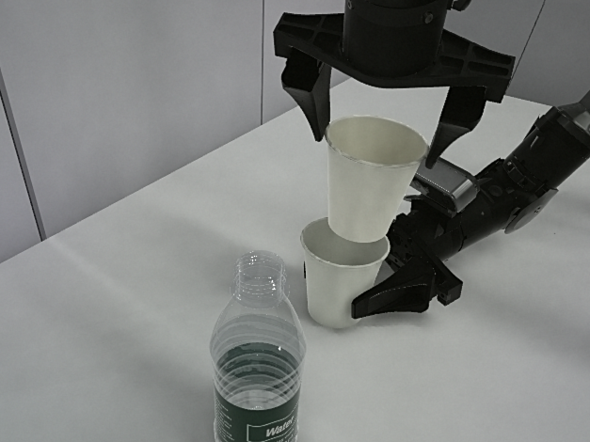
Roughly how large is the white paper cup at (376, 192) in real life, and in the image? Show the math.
Physical size ≈ 9.9 cm
Edge pixels: (376, 115), (376, 240)
Apparent size = 240 - 115 = 125 px
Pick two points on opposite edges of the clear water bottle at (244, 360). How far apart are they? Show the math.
Physical size ≈ 5.7 cm
Edge pixels: (211, 360), (304, 360)
Apparent size = 304 - 211 = 93 px
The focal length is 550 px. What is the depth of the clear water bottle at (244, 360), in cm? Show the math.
Depth = focal length · physical size / apparent size = 550 · 5.7 / 93 = 33.7 cm
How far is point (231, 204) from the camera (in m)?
0.677
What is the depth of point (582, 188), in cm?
73.6
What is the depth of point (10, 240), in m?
0.593
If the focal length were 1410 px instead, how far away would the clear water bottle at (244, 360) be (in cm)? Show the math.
Depth = focal length · physical size / apparent size = 1410 · 5.7 / 93 = 86.4 cm
